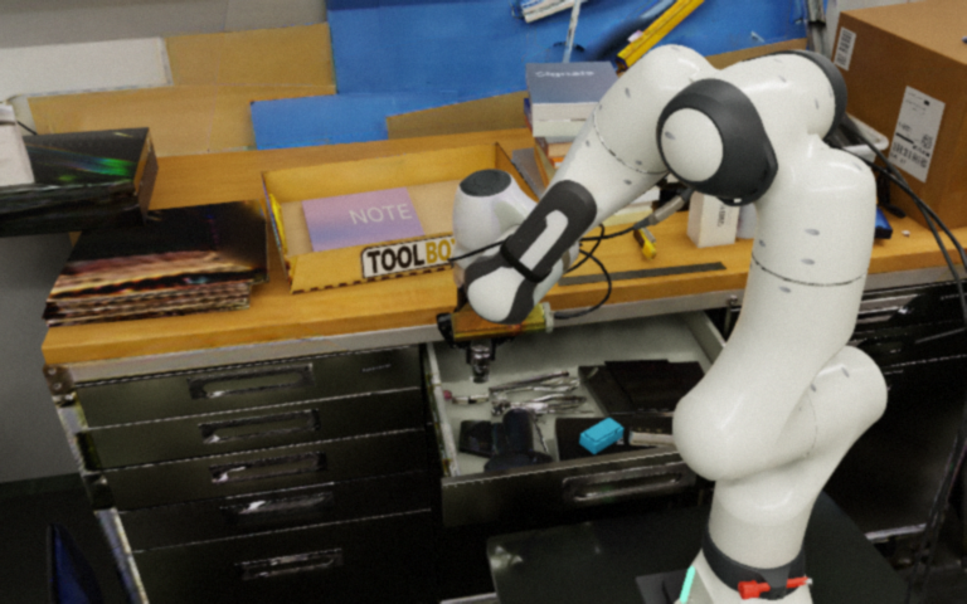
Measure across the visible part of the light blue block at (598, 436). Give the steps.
Physical span ≈ 6.9 cm
Endpoints: (583, 446), (620, 424)
Span in the image = √((620 − 583)² + (446 − 424)²) = 43 px
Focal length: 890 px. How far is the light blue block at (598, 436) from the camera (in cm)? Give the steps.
Depth = focal length × physical span ÷ span in the image = 890 × 6.9 ÷ 43 = 142.8 cm
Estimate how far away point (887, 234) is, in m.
1.610
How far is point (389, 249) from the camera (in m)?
1.530
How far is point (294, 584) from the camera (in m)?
1.778
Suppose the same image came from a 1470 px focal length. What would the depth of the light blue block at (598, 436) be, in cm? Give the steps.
Depth = focal length × physical span ÷ span in the image = 1470 × 6.9 ÷ 43 = 235.9 cm
